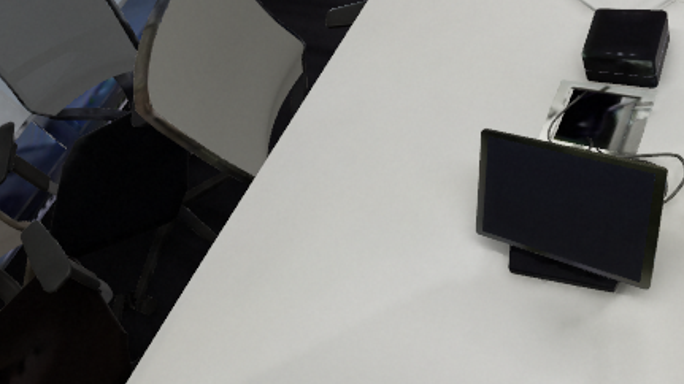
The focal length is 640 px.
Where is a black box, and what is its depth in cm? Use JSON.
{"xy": [626, 53], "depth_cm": 107.5}
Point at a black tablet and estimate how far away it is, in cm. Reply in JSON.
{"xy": [587, 230], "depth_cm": 90.7}
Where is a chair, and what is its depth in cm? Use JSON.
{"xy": [34, 378], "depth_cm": 162.3}
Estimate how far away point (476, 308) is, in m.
1.008
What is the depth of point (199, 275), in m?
1.273
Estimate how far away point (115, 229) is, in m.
1.841
